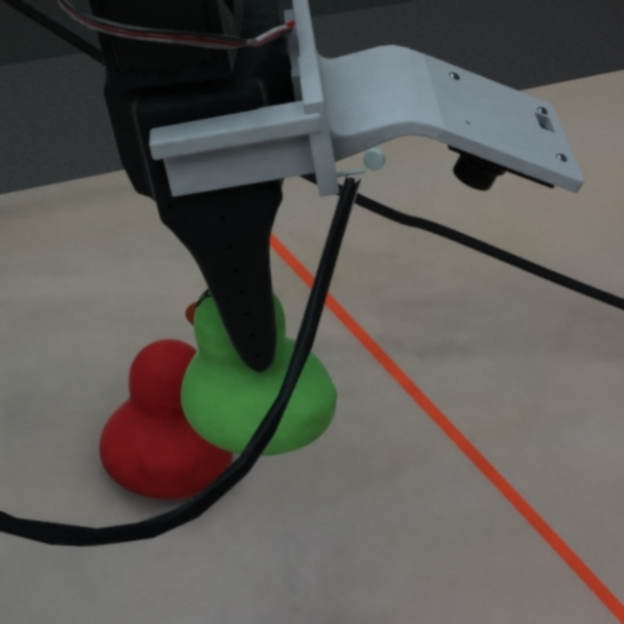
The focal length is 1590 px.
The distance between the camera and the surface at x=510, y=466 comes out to 22 in.
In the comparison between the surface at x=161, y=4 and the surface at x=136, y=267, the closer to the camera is the surface at x=161, y=4.
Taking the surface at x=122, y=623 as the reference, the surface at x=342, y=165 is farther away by 9 in.
